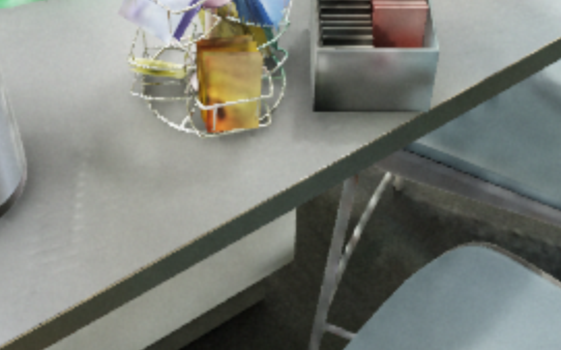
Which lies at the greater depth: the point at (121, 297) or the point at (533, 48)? The point at (533, 48)
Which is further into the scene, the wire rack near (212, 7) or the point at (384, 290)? The point at (384, 290)
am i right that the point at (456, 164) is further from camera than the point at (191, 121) Yes
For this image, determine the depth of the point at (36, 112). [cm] Roughly 109 cm
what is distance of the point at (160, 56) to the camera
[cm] Roughly 114 cm
